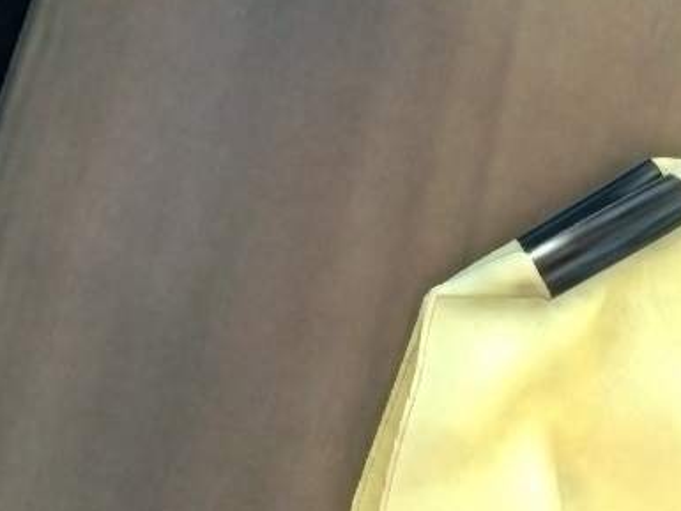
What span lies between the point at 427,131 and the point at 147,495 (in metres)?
0.142

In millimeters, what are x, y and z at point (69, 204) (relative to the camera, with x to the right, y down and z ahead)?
(-84, -17, 199)

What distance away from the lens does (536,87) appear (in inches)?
7.62

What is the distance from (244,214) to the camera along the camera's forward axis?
0.644ft

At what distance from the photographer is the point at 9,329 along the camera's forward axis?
0.651 feet

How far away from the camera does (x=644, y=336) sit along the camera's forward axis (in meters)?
0.176

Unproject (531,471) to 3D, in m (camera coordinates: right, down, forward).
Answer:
(0.056, 0.062, 0.174)

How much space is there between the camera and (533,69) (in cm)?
19.4

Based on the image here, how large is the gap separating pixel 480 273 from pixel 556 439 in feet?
0.187

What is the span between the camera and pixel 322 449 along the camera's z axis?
0.632 ft

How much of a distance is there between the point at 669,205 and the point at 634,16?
0.070 m

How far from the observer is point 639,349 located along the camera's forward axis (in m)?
0.176

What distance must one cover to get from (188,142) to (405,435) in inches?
4.42

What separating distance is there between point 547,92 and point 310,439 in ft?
0.439

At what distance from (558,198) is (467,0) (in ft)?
0.234

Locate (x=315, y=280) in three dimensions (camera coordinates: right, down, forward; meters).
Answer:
(-0.007, 0.007, 0.195)

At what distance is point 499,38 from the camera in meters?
0.195

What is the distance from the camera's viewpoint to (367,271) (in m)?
0.194
